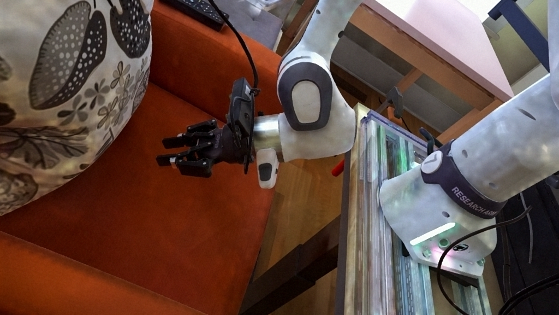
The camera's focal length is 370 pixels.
### what is distance of the spot at (434,138) to the camera
approx. 76.7 cm

### Straight-line distance, the spot at (434,138) to the spot at (477,177)?
approx. 27.7 cm

### Compared with the spot at (45,164), is the spot at (422,70) closer to the camera? True or false?
false

### How far into the scene is the spot at (106,15), counting from the camera?
approx. 49.4 cm

### Checking: how far is the spot at (45,164) from the spot at (422,70)?
approx. 140.4 cm

